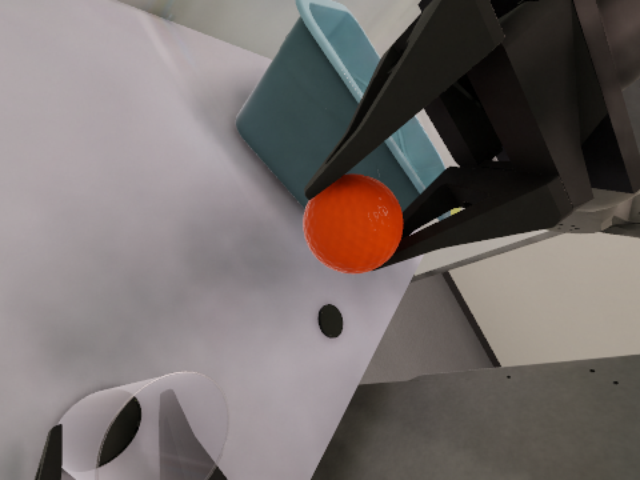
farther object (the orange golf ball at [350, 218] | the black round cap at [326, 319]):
black round cap
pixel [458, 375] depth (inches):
13.4
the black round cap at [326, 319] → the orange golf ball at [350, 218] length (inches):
11.8
